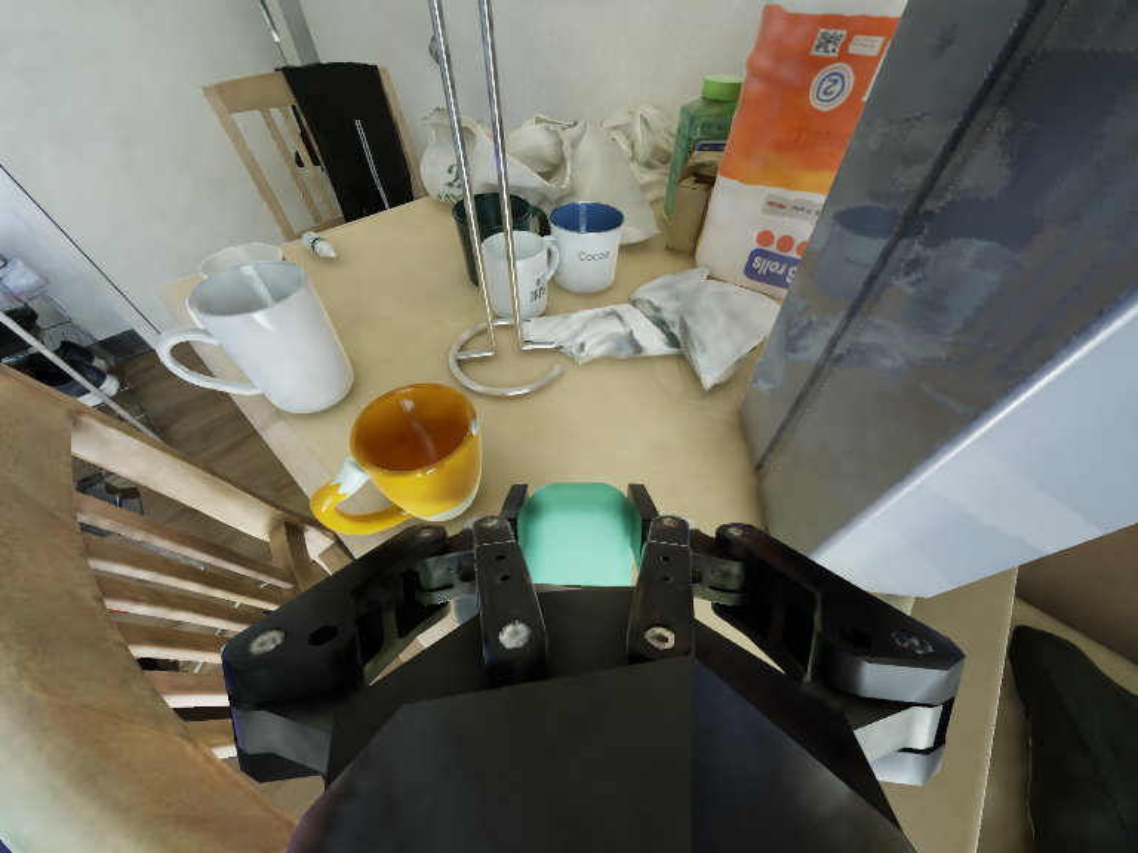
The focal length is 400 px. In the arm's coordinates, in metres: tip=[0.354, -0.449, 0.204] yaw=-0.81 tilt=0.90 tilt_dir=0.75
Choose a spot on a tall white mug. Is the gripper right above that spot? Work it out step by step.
Tall white mug: pixel (246, 301)
Going straight down, the gripper lands at: (571, 604)
Gap right in the picture ≈ -0.305 m
Gap up in the picture ≈ 0.244 m
Picture right, in the arm's axes = (cos(yaw), sin(yaw)) = (cos(-0.81), sin(-0.81)) = (0.689, -0.724)
Picture up, in the arm's axes = (-sin(yaw), cos(yaw)) = (0.724, 0.689)
Move = gap right × picture right + gap up × picture up = -0.305 × (0.689, -0.724) + 0.244 × (0.724, 0.689) = (-0.033, 0.389) m
New position = tip + move = (0.354, -0.449) + (-0.033, 0.389) = (0.321, -0.060) m
Length of the move = √((-0.033)² + 0.389²) = 0.390 m
Lined up (within 0.02 m)? 0.390 ≥ 0.02, so no
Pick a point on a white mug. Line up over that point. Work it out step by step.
White mug: pixel (581, 251)
Going straight down, the gripper lands at: (571, 604)
Gap right in the picture ≈ 0.013 m
Gap up in the picture ≈ 0.411 m
Picture right, in the arm's axes = (cos(yaw), sin(yaw)) = (cos(-0.81), sin(-0.81)) = (0.689, -0.724)
Picture up, in the arm's axes = (-sin(yaw), cos(yaw)) = (0.724, 0.689)
Move = gap right × picture right + gap up × picture up = 0.013 × (0.689, -0.724) + 0.411 × (0.724, 0.689) = (0.307, 0.274) m
New position = tip + move = (0.354, -0.449) + (0.307, 0.274) = (0.661, -0.175) m
Length of the move = √(0.307² + 0.274²) = 0.411 m
Lined up to begin with (within 0.02 m)? 0.411 ≥ 0.02, so no
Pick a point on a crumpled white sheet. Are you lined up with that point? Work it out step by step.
Crumpled white sheet: pixel (726, 326)
Going straight down, the gripper lands at: (571, 604)
Gap right in the picture ≈ 0.166 m
Gap up in the picture ≈ 0.270 m
Picture right, in the arm's axes = (cos(yaw), sin(yaw)) = (cos(-0.81), sin(-0.81)) = (0.689, -0.724)
Picture up, in the arm's axes = (-sin(yaw), cos(yaw)) = (0.724, 0.689)
Move = gap right × picture right + gap up × picture up = 0.166 × (0.689, -0.724) + 0.270 × (0.724, 0.689) = (0.310, 0.066) m
New position = tip + move = (0.354, -0.449) + (0.310, 0.066) = (0.664, -0.383) m
Length of the move = √(0.310² + 0.066²) = 0.317 m
Lined up (within 0.02 m)? 0.317 ≥ 0.02, so no
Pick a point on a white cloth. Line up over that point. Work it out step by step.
White cloth: pixel (569, 330)
Going straight down, the gripper lands at: (571, 604)
Gap right in the picture ≈ -0.001 m
Gap up in the picture ≈ 0.302 m
Picture right, in the arm's axes = (cos(yaw), sin(yaw)) = (cos(-0.81), sin(-0.81)) = (0.689, -0.724)
Picture up, in the arm's axes = (-sin(yaw), cos(yaw)) = (0.724, 0.689)
Move = gap right × picture right + gap up × picture up = -0.001 × (0.689, -0.724) + 0.302 × (0.724, 0.689) = (0.218, 0.209) m
New position = tip + move = (0.354, -0.449) + (0.218, 0.209) = (0.572, -0.240) m
Length of the move = √(0.218² + 0.209²) = 0.302 m
Lined up to begin with (within 0.02 m)? 0.302 ≥ 0.02, so no
